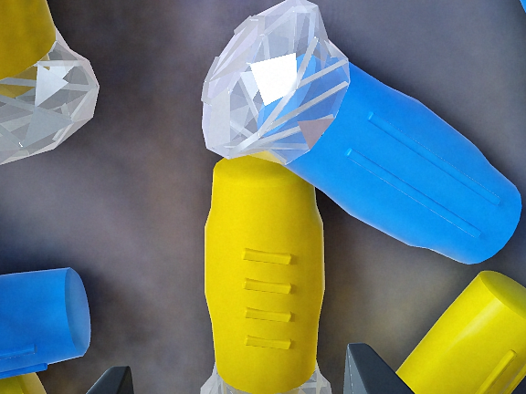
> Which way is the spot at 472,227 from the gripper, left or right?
The spot at 472,227 is positioned to the gripper's right.
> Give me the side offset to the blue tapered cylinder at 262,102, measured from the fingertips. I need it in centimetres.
The off-center distance of the blue tapered cylinder at 262,102 from the gripper centerline is 0.4 centimeters to the right.
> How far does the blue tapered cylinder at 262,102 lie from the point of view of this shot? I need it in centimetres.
From where the picture was taken, the blue tapered cylinder at 262,102 is about 10.0 centimeters away.
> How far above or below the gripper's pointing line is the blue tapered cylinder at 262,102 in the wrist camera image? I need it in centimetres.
In the wrist camera image, the vertical offset of the blue tapered cylinder at 262,102 from the gripper's pointing line is 4.3 centimeters up.
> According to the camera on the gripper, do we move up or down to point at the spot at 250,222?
Going by the hand-eye camera, the hand must shift toward the spot at 250,222 up.
